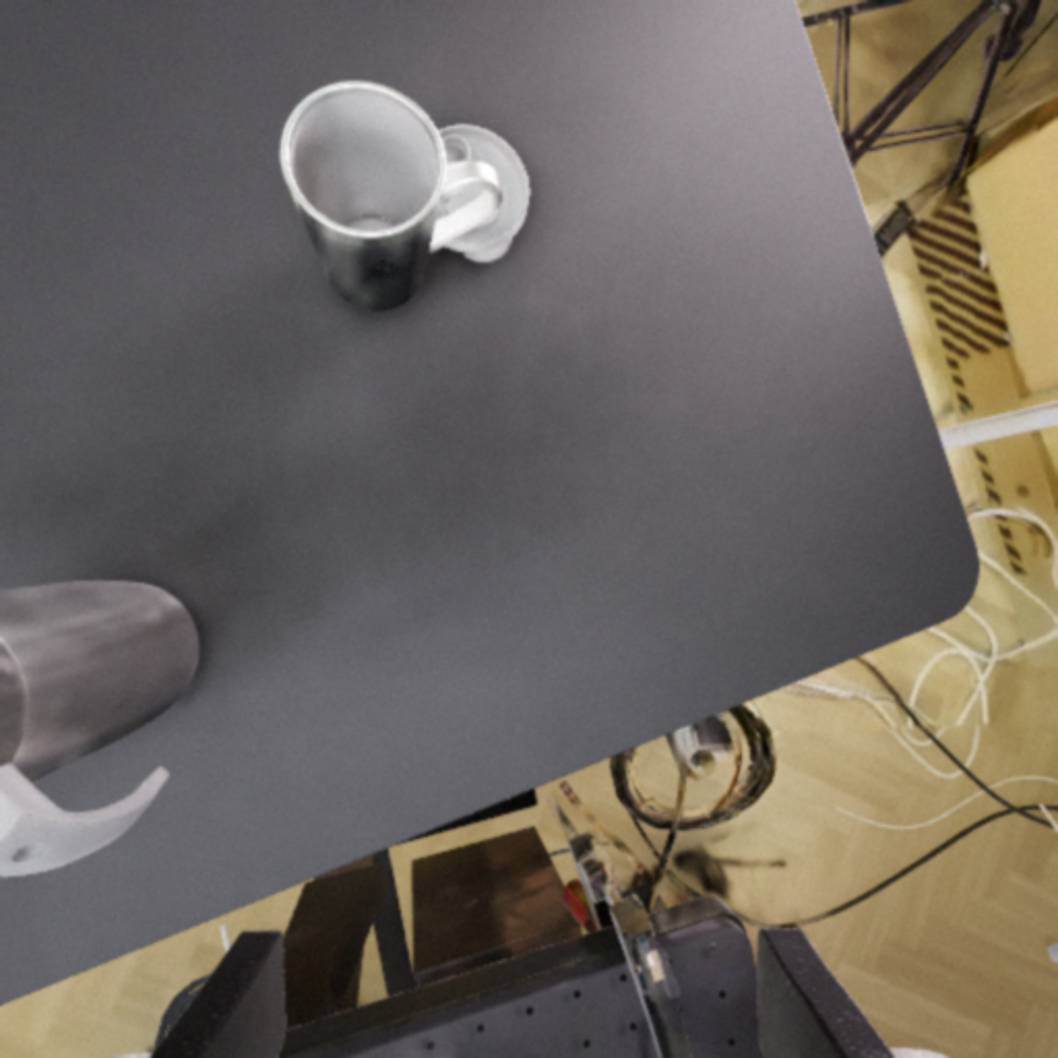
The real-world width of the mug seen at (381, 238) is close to 4.7 inches.
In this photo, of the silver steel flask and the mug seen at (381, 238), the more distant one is the mug.
